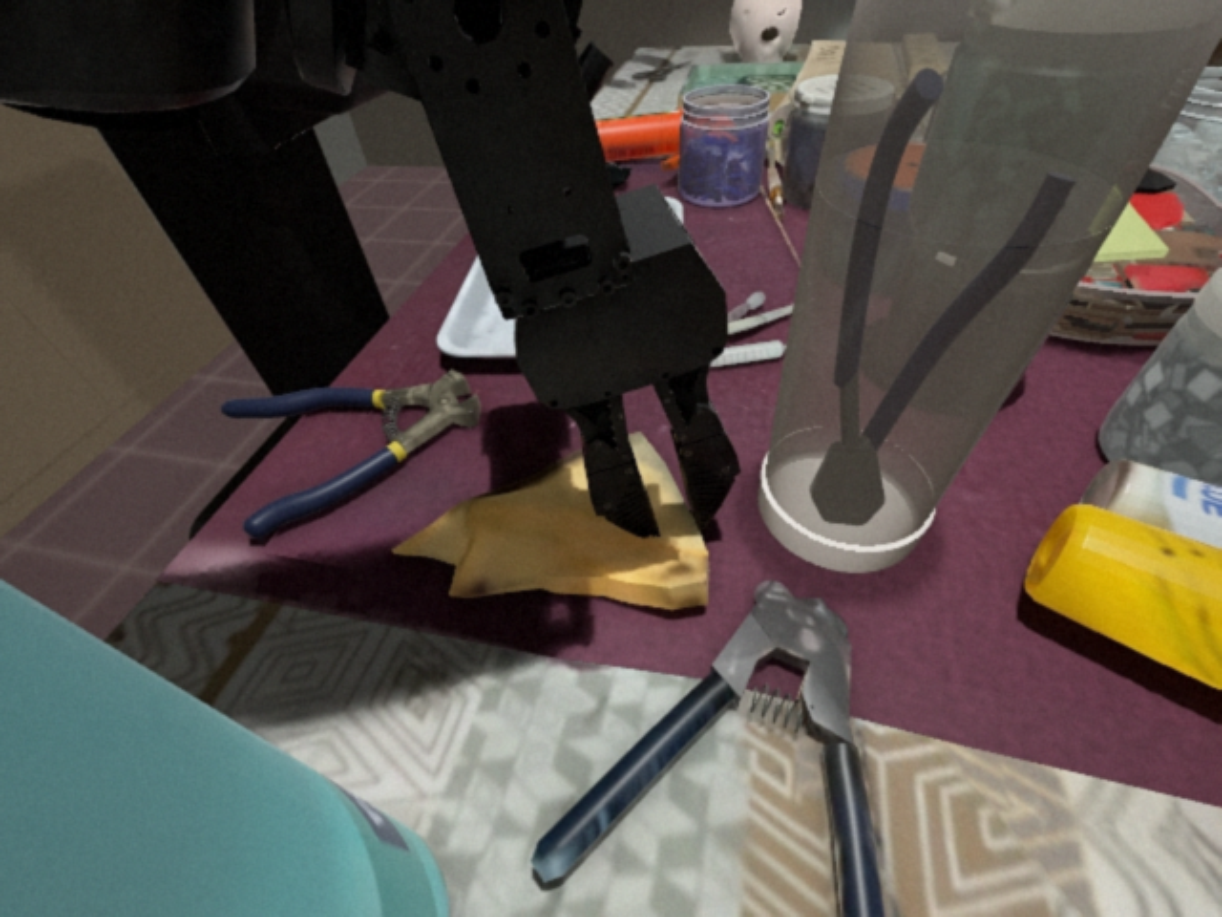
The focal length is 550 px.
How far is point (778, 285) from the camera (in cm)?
53.8
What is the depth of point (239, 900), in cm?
10.7
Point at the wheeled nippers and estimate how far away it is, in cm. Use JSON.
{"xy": [787, 639], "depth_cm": 27.6}
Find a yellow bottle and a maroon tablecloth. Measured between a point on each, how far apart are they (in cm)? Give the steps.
Yellow bottle: at (1161, 577), depth ≈ 24.4 cm
Maroon tablecloth: at (283, 476), depth ≈ 40.0 cm
Offset in the image plane ≈ 48.4 cm
Depth offset = 40.0 − 24.4 = 15.6 cm
Total distance = √(offset in the image plane² + depth offset²) = √(48.4² + 15.6²) = 50.9 cm
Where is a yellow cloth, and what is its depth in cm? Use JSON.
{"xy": [548, 554], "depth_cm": 31.5}
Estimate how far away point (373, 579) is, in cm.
33.5
